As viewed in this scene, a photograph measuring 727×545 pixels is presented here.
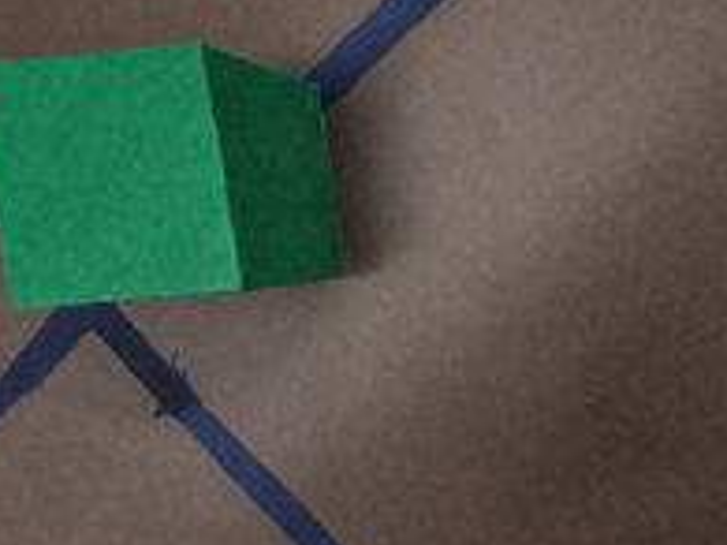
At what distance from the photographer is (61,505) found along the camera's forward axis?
24.5 centimetres

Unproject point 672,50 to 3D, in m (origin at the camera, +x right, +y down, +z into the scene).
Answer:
(0.080, -0.058, 0.166)

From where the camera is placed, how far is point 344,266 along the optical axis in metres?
0.205

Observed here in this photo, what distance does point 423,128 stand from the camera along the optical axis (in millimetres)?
193

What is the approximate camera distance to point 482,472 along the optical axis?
0.648 feet

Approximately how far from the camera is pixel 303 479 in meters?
0.217

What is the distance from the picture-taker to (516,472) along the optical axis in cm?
19.4

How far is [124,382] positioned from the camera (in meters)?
0.233

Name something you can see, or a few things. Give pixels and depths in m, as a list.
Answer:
- green cube (143,151): 0.163 m

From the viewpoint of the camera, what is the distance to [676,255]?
17.1 centimetres
